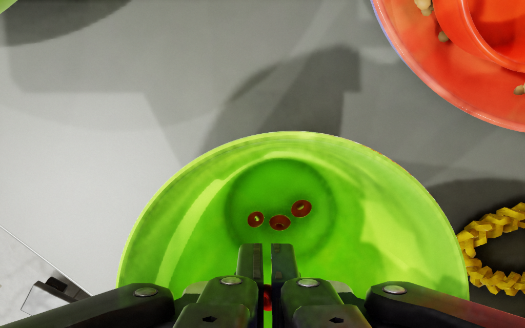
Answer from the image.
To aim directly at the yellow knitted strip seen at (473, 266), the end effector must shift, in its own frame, down.
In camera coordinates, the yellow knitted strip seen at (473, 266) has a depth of 233 mm.
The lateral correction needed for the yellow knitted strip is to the right.
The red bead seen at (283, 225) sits 65 mm from the gripper's fingertips.
